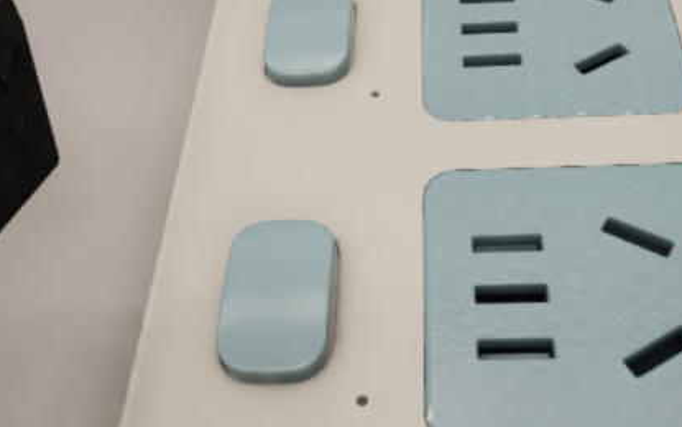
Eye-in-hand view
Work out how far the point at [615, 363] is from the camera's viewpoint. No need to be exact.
8 cm.

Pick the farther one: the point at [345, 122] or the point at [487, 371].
The point at [345, 122].

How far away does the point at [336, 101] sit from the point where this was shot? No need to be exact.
10 cm.

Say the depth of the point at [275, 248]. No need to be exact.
9 cm.

